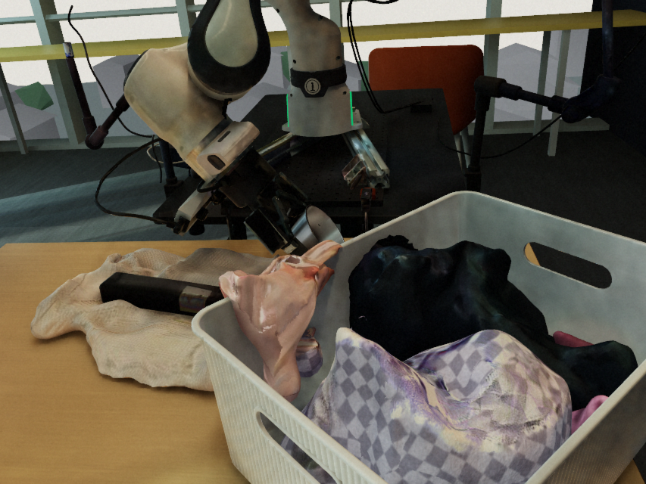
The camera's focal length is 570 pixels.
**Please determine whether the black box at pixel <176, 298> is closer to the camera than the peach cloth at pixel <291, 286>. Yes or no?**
No

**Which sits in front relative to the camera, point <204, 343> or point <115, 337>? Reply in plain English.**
Between point <204, 343> and point <115, 337>, the one that comes first in depth is point <204, 343>.

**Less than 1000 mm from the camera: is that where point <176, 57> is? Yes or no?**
Yes

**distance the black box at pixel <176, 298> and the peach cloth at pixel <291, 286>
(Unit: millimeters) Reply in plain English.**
The black box at pixel <176, 298> and the peach cloth at pixel <291, 286> are 281 mm apart.

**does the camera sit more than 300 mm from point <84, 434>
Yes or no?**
Yes

